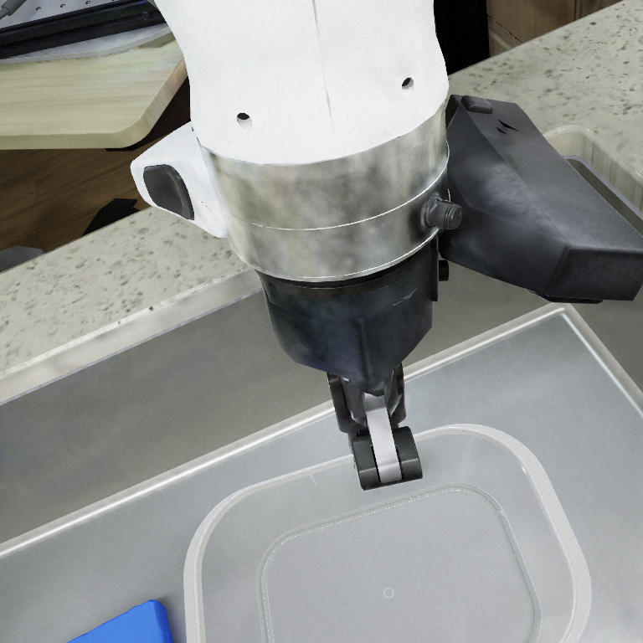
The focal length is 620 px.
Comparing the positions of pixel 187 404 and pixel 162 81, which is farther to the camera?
pixel 162 81

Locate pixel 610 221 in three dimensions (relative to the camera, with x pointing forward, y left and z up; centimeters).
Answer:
(22.0, -10.3, 3.5)

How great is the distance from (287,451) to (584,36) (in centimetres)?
32.8

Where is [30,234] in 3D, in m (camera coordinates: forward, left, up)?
(1.956, 0.915, 0.275)

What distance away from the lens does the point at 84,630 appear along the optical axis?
40.3cm

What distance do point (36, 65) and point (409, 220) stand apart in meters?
0.66

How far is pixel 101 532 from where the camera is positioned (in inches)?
17.32

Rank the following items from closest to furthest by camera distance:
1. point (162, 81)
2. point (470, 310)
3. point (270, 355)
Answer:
1. point (270, 355)
2. point (470, 310)
3. point (162, 81)

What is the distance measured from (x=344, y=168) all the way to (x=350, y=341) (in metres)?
0.08

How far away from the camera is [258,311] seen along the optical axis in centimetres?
35.7

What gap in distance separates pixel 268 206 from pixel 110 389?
0.21 meters

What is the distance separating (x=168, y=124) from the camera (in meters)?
0.67

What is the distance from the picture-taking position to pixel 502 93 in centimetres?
36.7

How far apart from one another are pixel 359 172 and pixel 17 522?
38.1cm

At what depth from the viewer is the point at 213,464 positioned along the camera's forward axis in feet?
1.47

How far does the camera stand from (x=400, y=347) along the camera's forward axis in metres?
0.25

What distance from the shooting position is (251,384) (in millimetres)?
405

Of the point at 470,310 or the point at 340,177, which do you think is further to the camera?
the point at 470,310

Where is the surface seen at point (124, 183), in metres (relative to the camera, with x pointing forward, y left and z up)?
(1.982, 0.628, 0.439)

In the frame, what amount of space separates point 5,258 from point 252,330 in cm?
174.8

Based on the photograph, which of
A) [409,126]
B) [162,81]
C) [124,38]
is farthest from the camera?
[124,38]

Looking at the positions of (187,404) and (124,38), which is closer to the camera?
(187,404)

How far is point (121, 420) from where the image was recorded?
0.39 meters
